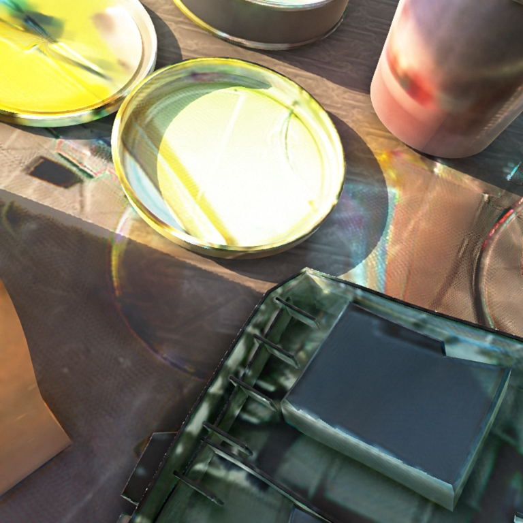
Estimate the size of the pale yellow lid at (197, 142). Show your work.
True size: about 13.6 cm
Endpoints: (121, 104), (333, 210)
Apparent size = sqrt((333 - 121)^2 + (210 - 104)^2) = 237 px
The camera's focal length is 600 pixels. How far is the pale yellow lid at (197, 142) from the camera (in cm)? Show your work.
Distance from the camera = focal length * true size / apparent size = 600 * 13.6 / 237 = 34.4 cm
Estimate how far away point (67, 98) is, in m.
0.346
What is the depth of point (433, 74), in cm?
32.8
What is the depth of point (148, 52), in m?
0.375
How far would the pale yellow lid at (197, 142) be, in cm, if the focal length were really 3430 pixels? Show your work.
Distance from the camera = focal length * true size / apparent size = 3430 * 13.6 / 237 = 196.8 cm
